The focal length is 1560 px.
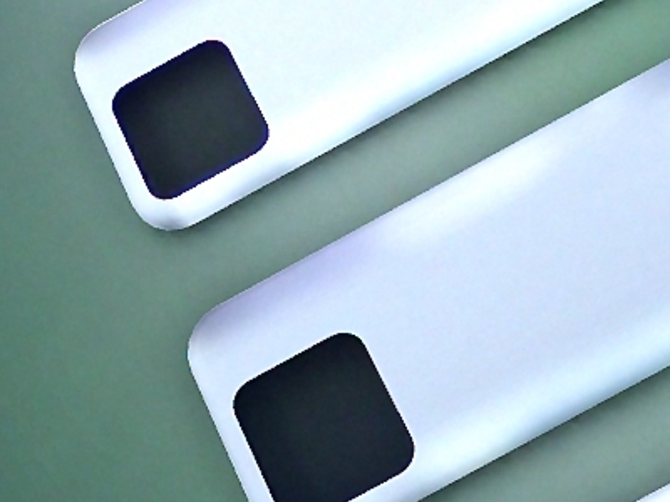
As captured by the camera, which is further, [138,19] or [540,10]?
[138,19]

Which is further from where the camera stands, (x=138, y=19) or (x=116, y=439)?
(x=138, y=19)

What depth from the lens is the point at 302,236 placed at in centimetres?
31.5

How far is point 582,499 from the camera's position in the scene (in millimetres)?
276

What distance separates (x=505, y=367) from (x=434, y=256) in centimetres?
2.7

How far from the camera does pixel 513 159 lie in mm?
301

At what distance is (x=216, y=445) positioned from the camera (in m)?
0.300

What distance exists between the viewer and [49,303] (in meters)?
0.324

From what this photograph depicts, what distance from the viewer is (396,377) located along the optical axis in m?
0.289

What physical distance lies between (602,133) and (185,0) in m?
0.098

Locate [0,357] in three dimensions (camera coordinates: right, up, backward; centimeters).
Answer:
(-6.8, -2.2, -32.2)

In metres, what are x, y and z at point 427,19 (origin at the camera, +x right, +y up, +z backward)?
(0.019, 0.047, -0.320)

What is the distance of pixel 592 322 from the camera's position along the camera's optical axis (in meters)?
0.283

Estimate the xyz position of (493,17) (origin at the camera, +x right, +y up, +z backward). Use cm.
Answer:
(3.2, 4.7, -31.6)

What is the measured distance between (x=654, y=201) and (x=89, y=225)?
11.8cm

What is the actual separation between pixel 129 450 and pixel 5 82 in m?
0.095

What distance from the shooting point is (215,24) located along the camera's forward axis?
1.098 ft

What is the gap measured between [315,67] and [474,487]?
9.5cm

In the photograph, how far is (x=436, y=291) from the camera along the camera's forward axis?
29.4cm

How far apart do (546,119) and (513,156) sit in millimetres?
14
